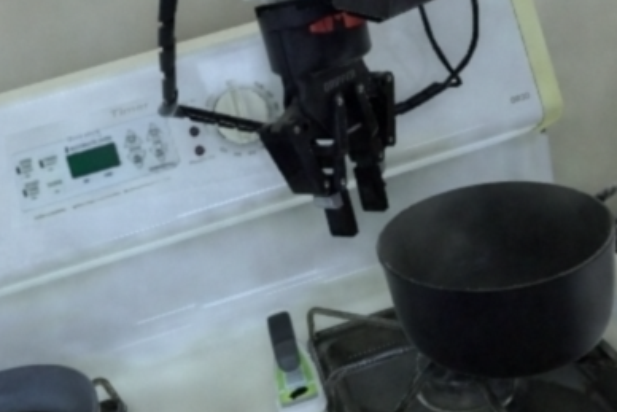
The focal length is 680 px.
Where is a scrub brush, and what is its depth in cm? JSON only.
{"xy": [296, 400], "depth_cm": 51.5}
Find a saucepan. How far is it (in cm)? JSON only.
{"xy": [555, 252], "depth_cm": 56.4}
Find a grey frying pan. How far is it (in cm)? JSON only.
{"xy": [45, 390], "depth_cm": 55.3}
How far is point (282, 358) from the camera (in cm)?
50.6
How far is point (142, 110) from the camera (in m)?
0.611
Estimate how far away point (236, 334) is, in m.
0.676
